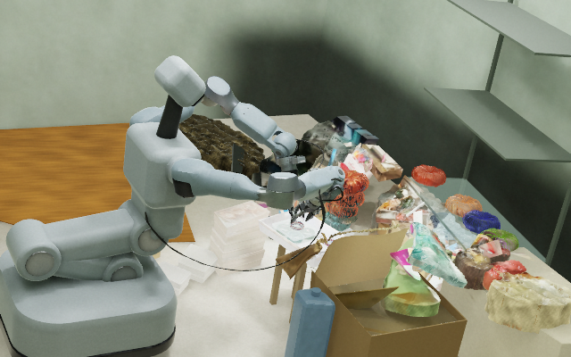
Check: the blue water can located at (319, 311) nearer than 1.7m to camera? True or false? False
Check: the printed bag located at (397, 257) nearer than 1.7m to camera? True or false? False
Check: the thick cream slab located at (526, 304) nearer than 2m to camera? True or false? False
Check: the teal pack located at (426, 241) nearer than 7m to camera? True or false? True
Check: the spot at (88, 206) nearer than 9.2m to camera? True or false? True
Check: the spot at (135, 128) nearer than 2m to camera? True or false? False
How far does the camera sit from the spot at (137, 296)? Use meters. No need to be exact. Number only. 3.3
